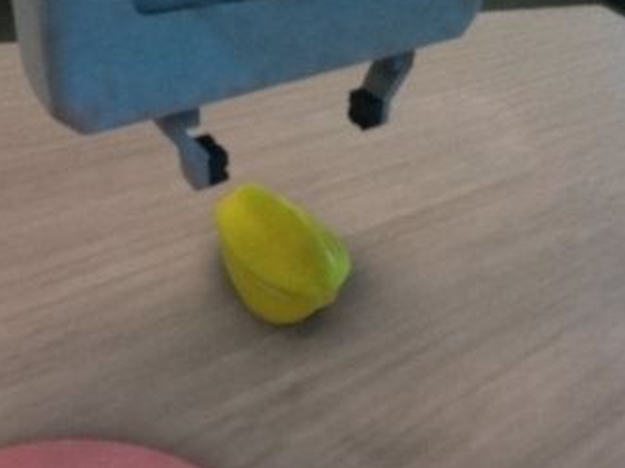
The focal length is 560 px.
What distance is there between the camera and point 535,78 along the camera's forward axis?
574 mm

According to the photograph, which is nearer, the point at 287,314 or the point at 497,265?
the point at 287,314

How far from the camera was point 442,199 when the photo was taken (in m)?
0.415

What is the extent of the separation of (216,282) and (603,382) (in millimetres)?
229

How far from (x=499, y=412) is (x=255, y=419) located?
122mm

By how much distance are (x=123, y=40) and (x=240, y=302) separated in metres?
0.193

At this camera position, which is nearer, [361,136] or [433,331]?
[433,331]

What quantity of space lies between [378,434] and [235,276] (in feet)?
0.398

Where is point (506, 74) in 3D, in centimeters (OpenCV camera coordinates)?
(21.6, -17.7, 57.7)

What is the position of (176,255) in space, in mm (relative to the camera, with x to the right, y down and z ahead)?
(-82, 11, 366)

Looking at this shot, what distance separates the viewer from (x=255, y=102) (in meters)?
0.506

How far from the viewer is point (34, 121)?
0.468m

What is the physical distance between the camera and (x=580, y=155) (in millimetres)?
466

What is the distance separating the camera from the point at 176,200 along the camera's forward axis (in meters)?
0.403

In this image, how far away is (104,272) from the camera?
35.5 centimetres

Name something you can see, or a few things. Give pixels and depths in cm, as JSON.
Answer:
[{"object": "yellow starfruit", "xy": [287, 257], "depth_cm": 30.4}]

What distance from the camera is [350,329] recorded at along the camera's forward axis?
1.075 feet

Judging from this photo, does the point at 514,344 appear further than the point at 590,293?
No
